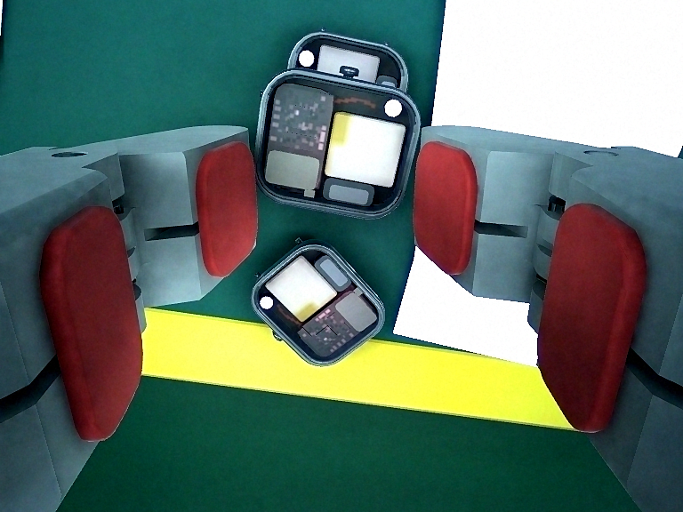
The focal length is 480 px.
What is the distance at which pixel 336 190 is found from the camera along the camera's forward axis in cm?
14.1

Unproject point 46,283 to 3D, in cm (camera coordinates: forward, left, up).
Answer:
(5.5, 3.3, -0.3)

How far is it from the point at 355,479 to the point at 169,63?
0.625 ft

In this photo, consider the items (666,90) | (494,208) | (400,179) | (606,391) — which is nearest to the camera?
(606,391)

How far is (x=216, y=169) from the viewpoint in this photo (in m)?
0.109

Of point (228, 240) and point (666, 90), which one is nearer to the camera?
point (228, 240)

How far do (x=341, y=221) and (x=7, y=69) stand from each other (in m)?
0.119

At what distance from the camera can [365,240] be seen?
0.586ft

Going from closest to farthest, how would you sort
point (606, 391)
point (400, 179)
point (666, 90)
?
point (606, 391)
point (400, 179)
point (666, 90)

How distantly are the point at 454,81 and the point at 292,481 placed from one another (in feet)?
0.608

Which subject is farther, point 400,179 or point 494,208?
point 400,179

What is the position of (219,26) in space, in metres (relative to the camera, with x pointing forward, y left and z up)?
(0.151, 0.038, 0.072)

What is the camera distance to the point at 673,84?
15.9cm

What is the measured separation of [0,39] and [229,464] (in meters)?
0.185

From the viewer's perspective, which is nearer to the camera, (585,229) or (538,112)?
(585,229)

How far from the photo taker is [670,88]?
159mm

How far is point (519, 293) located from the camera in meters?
0.110

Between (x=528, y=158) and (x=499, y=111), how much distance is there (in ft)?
0.226

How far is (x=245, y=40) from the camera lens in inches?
6.01

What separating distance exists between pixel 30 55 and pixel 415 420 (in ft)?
0.652

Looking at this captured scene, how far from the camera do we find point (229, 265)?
4.72 inches

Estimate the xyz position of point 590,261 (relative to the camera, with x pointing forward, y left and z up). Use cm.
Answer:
(6.5, -3.3, -0.1)

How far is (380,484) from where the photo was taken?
0.743 ft
